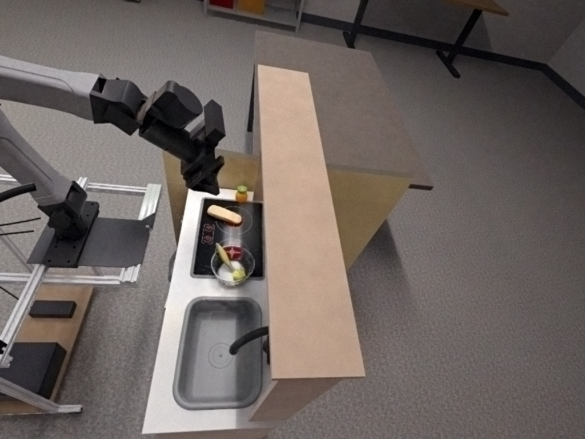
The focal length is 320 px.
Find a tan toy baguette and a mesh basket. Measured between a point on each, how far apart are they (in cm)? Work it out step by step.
Tan toy baguette: at (222, 212), depth ≈ 92.8 cm
Mesh basket: at (224, 276), depth ≈ 82.7 cm
Gap across the image ≈ 17.3 cm
Depth gap = 92.8 − 82.7 = 10.1 cm
Total distance = √(gap across the image² + depth gap²) = √(17.3² + 10.1²) = 20.0 cm
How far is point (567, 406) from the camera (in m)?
1.520
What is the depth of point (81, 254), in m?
0.785
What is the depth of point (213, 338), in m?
0.793
